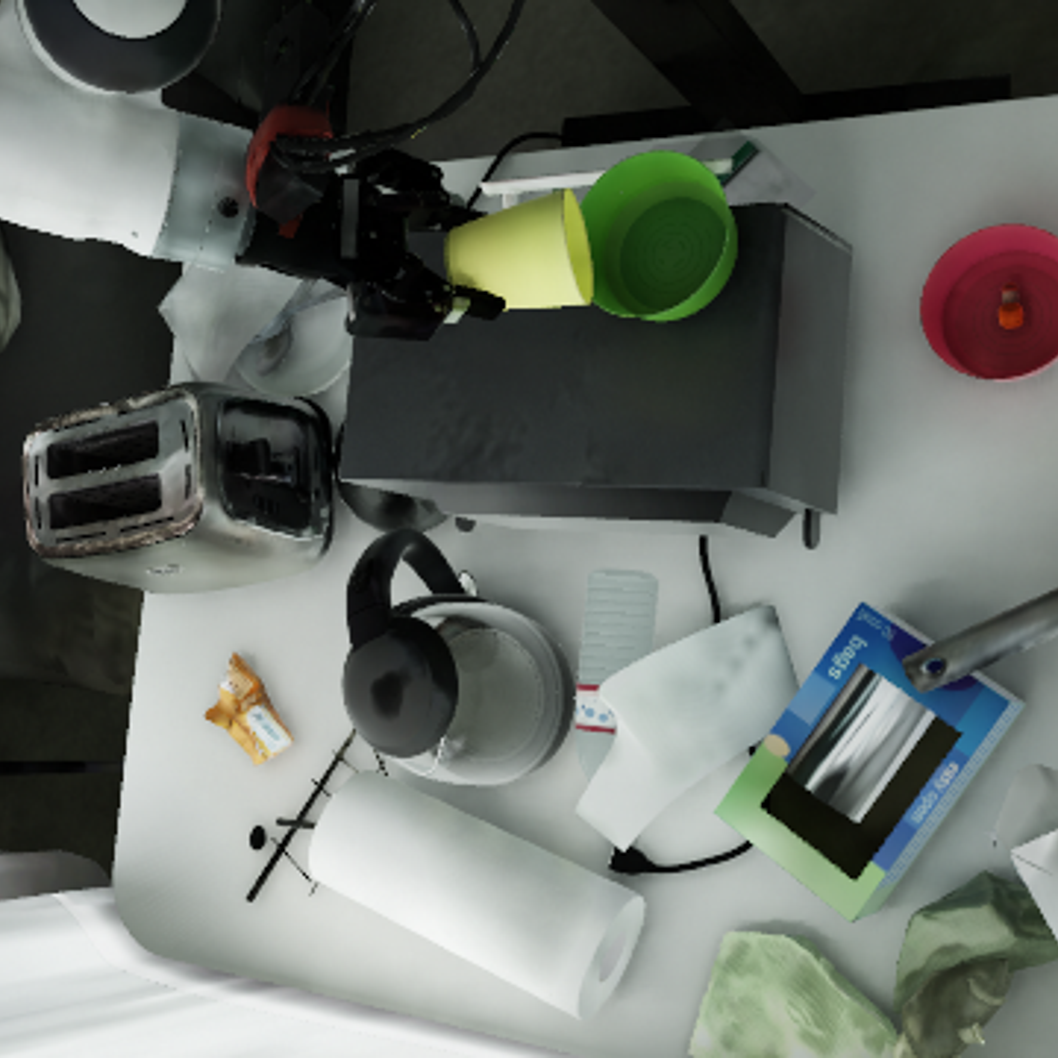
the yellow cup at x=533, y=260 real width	6.4 centimeters
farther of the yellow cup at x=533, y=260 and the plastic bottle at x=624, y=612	The plastic bottle
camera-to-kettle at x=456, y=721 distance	110.4 centimeters
